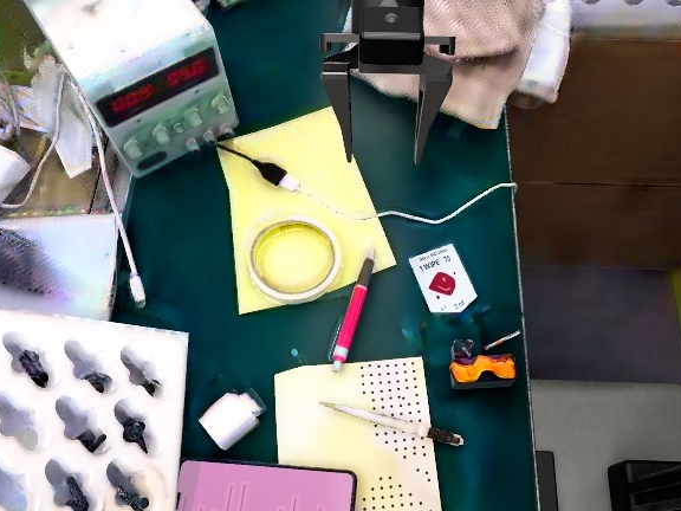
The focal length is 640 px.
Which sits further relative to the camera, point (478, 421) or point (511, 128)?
point (511, 128)

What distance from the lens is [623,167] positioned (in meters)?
1.025

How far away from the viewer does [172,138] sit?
69.2cm

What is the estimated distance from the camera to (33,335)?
53.4cm

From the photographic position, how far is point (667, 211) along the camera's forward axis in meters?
1.163

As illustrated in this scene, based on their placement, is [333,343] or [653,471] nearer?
[333,343]

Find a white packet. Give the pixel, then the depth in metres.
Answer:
(455,293), 0.653 metres

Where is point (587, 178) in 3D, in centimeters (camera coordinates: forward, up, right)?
(106.4, 13.1, 41.6)

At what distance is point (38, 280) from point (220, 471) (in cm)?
27.1

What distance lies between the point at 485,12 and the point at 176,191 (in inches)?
15.10

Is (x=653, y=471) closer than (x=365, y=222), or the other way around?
(x=365, y=222)

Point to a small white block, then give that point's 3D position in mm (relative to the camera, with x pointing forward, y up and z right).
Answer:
(228, 420), at (584, -149, -100)

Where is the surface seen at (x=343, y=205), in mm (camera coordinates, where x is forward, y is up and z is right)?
(702, 55, 4)

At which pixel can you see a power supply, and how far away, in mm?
(173, 110), 659 mm

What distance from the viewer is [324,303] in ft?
2.155

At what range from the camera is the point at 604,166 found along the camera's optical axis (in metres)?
1.024

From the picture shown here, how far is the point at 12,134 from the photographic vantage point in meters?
0.759

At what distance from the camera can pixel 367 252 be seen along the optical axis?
67.7 centimetres

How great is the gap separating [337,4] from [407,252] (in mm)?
364

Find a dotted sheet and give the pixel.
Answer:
[387, 460]

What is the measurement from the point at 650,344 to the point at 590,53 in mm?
844
